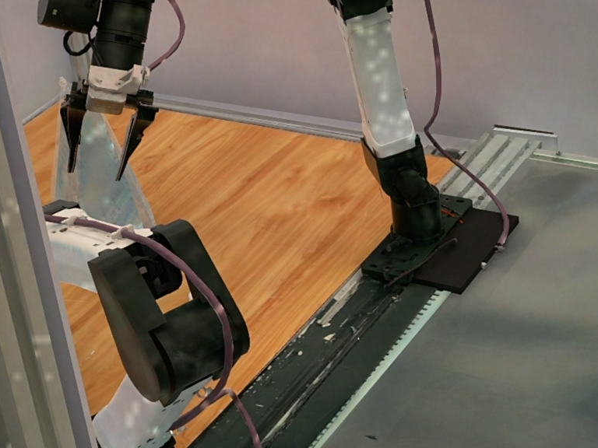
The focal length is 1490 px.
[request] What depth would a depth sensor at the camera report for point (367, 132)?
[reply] The depth is 1.84 m.
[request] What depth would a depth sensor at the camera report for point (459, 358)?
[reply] The depth is 1.72 m.
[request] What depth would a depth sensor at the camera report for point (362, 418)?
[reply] The depth is 1.65 m.
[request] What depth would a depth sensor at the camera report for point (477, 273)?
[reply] The depth is 1.87 m.
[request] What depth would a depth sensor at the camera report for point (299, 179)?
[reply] The depth is 2.13 m.
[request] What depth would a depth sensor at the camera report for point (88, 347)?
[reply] The depth is 1.82 m.
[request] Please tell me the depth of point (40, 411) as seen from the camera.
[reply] Point (40, 411) sits about 0.89 m away.
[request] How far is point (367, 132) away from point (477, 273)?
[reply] They're about 0.22 m apart.
